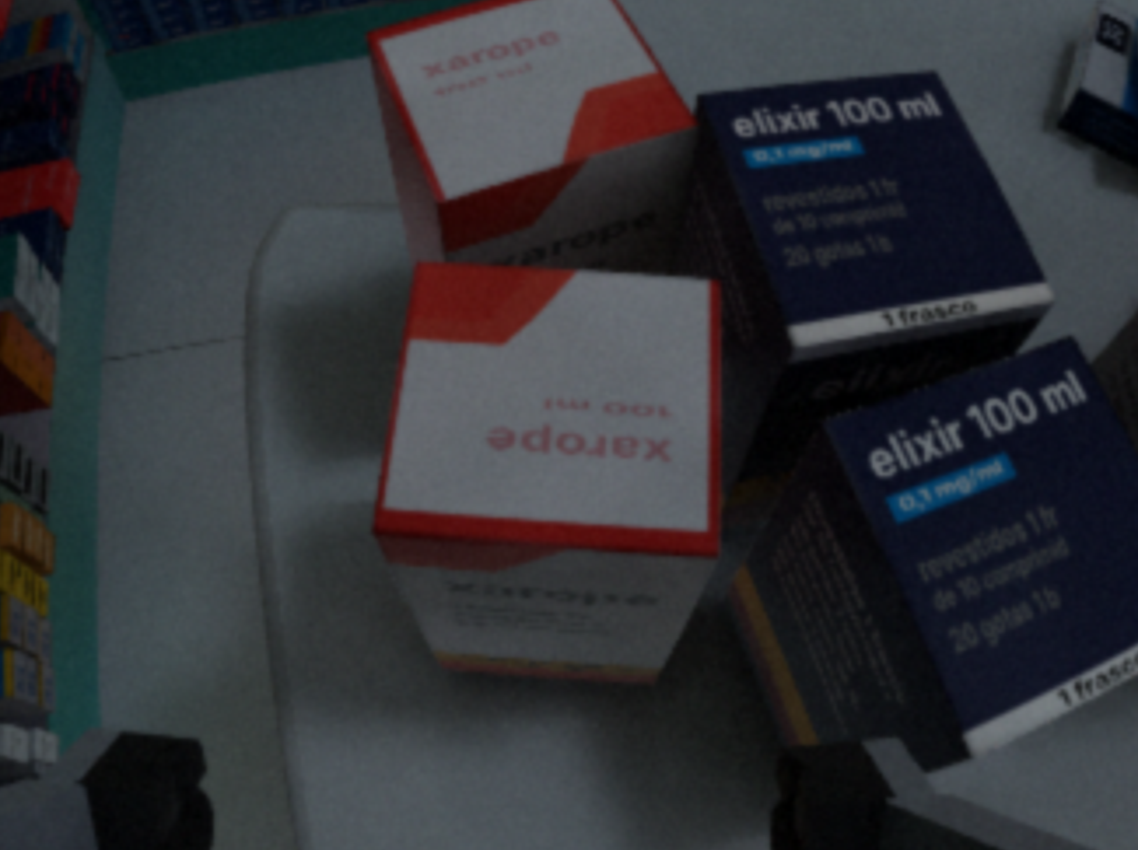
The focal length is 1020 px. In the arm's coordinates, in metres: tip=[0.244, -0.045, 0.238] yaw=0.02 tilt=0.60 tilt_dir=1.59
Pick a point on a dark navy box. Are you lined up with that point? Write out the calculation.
Dark navy box: pixel (964, 515)
Spot straight below the gripper: (522, 836)
Gap right in the image ≈ 0.082 m
Gap up in the image ≈ 0.049 m
Image right, in the arm's axes = (cos(yaw), sin(yaw)) = (cos(0.02), sin(0.02)) = (1.000, 0.020)
Image up, in the arm's axes = (-sin(yaw), cos(yaw)) = (-0.020, 1.000)
Move = gap right × image right + gap up × image up = 0.082 × (1.000, 0.020) + 0.049 × (-0.020, 1.000) = (0.081, 0.051) m
Target = tip + move = (0.244, -0.045) + (0.081, 0.051) = (0.325, 0.006) m
Distance to move = √(0.081² + 0.051²) = 0.096 m
Lined up (within 0.02 m)? 0.096 ≥ 0.02, so no
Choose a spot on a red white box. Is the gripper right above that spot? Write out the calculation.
Red white box: pixel (540, 141)
Spot straight below the gripper: (522, 836)
Gap right in the image ≈ 0.005 m
Gap up in the image ≈ 0.135 m
Image right, in the arm's axes = (cos(yaw), sin(yaw)) = (cos(0.02), sin(0.02)) = (1.000, 0.020)
Image up, in the arm's axes = (-sin(yaw), cos(yaw)) = (-0.020, 1.000)
Move = gap right × image right + gap up × image up = 0.005 × (1.000, 0.020) + 0.135 × (-0.020, 1.000) = (0.002, 0.135) m
Target = tip + move = (0.244, -0.045) + (0.002, 0.135) = (0.246, 0.090) m
Distance to move = √(0.002² + 0.135²) = 0.135 m
Lined up (within 0.02 m)? 0.135 ≥ 0.02, so no
